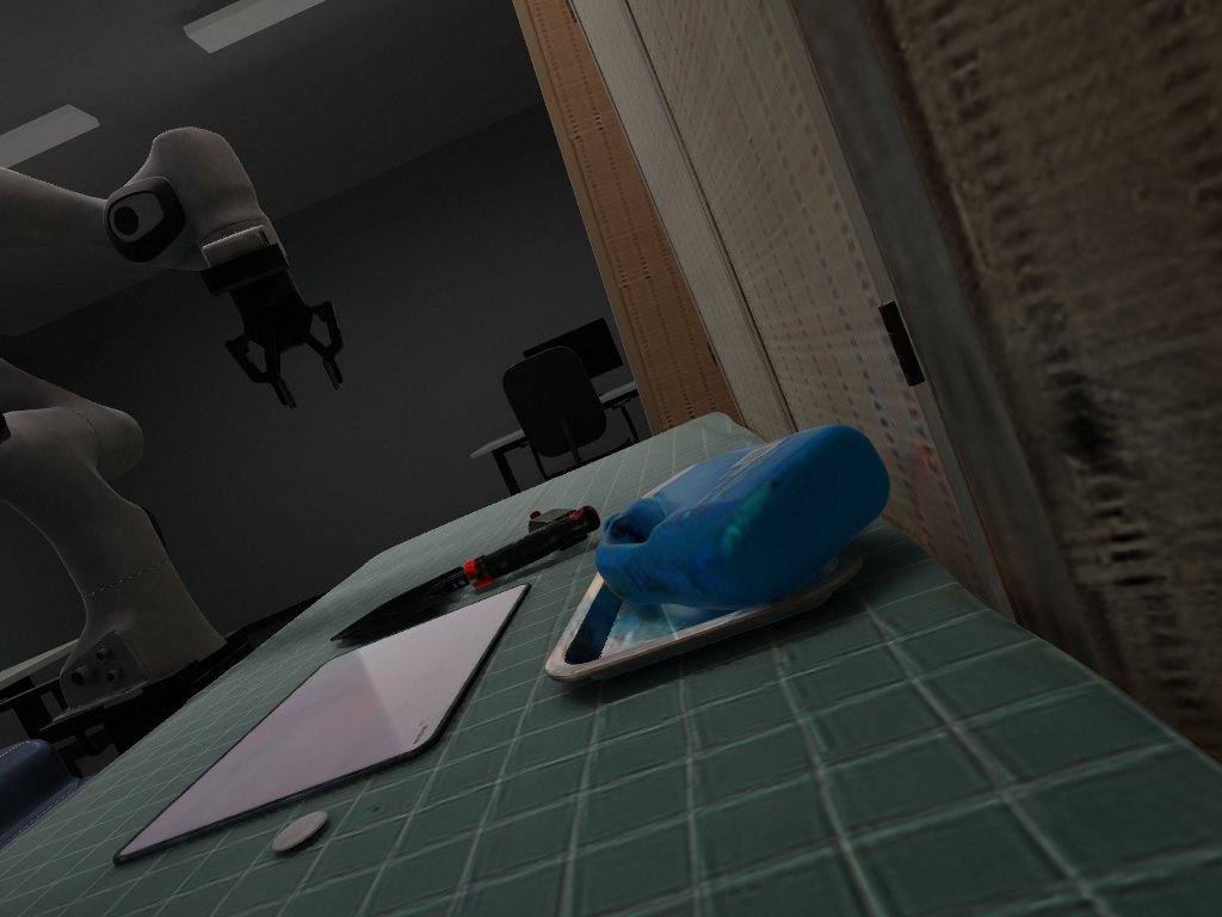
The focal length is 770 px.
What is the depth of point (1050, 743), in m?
0.242
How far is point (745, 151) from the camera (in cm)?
55.7
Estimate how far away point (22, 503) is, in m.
0.948
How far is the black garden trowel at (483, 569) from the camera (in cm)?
82.0
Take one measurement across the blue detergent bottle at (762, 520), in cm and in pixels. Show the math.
Physical size ≈ 18.9 cm
Opposite edges: (601, 577), (888, 477)
Size in pixels = √((888 − 601)² + (577 − 477)²) = 304 px
